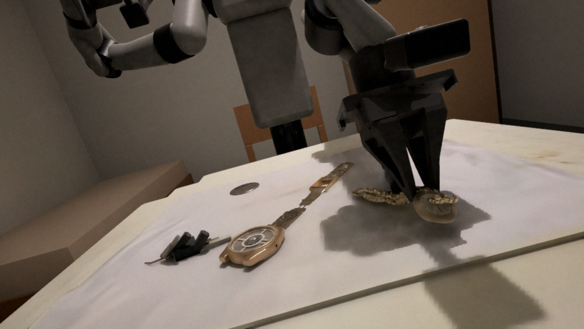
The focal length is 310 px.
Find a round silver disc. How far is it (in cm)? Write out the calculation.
Pixel: (242, 187)
Edge pixels: (229, 193), (259, 183)
Apparent size = sqrt((259 - 229)**2 + (193 - 183)**2) = 32 px
True size ~ 5.1 cm
Distance = focal length * true size / apparent size = 310 * 5.1 / 32 = 49.4 cm
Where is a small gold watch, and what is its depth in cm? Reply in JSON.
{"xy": [440, 209], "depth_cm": 24.8}
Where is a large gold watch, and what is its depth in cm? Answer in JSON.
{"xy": [238, 247], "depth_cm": 30.5}
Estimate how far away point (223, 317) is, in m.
0.224
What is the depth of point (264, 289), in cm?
24.2
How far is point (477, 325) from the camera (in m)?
0.169
